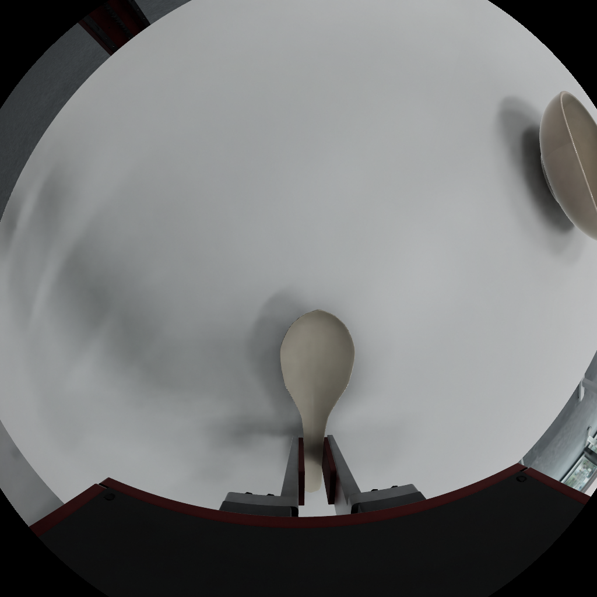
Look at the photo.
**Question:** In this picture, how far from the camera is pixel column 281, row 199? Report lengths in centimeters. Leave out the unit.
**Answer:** 14.0

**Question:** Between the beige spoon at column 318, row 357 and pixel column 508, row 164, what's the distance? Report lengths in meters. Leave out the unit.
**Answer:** 0.228

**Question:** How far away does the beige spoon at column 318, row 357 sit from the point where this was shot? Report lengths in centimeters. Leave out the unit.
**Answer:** 12.4

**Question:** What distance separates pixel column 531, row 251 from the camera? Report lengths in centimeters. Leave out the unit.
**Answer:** 14.2

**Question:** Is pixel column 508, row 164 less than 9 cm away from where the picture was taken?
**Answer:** no

